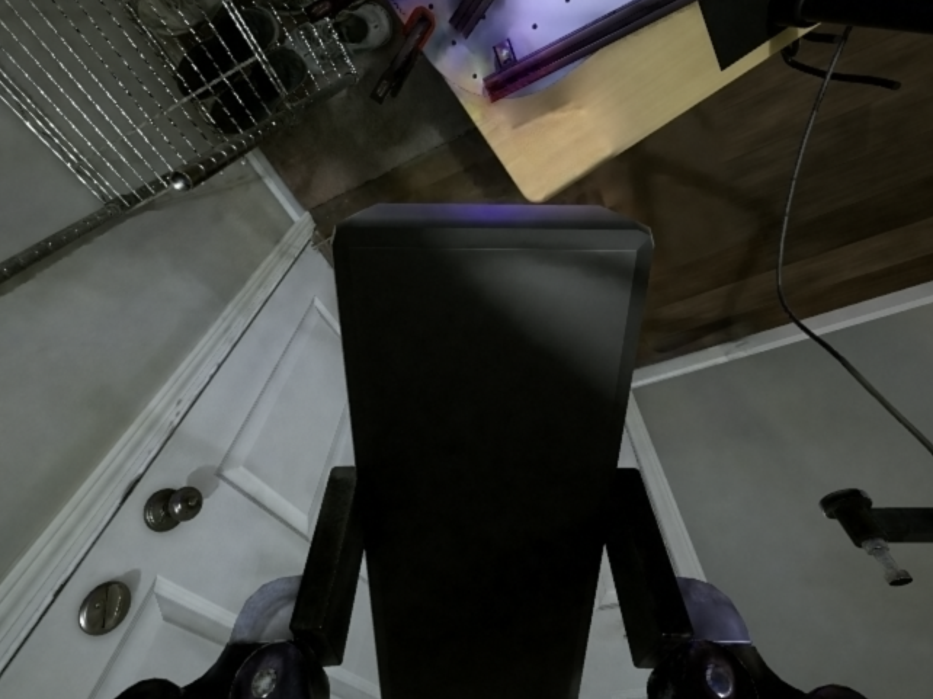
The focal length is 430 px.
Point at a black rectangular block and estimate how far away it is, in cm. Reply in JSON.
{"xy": [465, 567], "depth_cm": 11.1}
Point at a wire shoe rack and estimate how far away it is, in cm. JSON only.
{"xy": [194, 175], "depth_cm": 42.6}
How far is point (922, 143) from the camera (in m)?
1.23
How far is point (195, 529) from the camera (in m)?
0.74
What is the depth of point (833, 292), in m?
1.54
